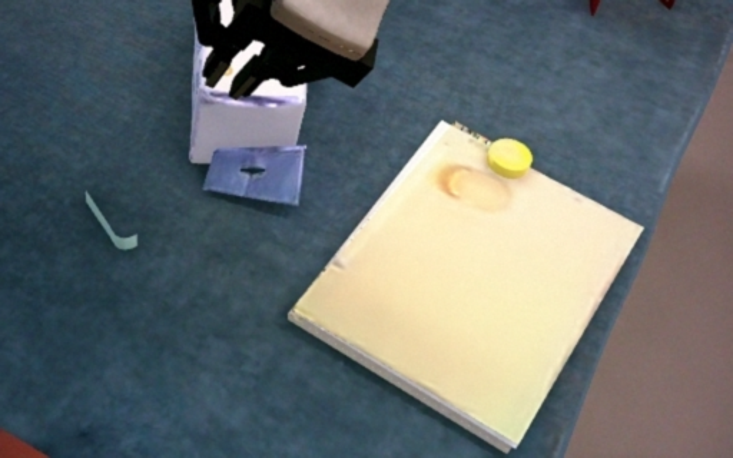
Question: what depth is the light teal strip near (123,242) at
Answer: It's roughly 35.1 inches from the lens.

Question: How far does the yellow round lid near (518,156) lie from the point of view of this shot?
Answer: Looks like 39.8 inches.

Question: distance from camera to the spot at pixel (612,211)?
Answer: 39.6 inches or so.

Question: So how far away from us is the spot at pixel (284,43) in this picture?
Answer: 25.4 inches from the camera.

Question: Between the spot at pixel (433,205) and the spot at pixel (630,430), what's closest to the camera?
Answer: Pretty sure it's the spot at pixel (433,205).

